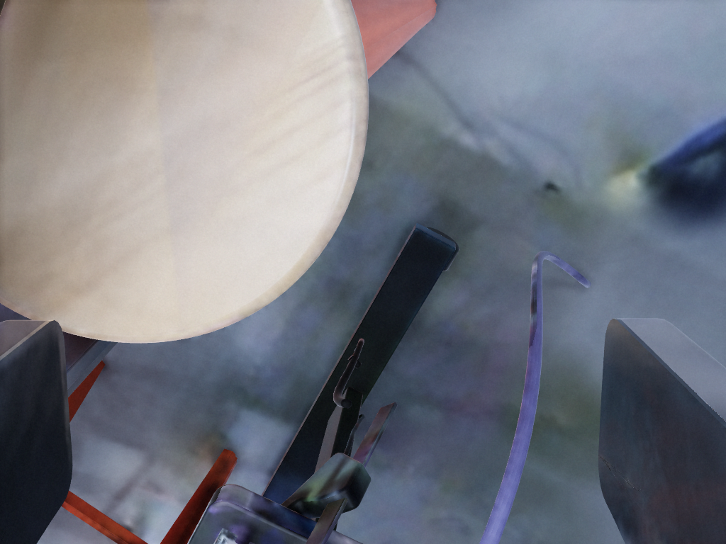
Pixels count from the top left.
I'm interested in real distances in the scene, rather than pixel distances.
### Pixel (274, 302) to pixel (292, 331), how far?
5 centimetres.

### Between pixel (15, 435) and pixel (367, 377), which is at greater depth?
Pixel (367, 377).

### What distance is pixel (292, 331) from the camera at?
126 centimetres.

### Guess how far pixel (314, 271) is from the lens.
122 centimetres.

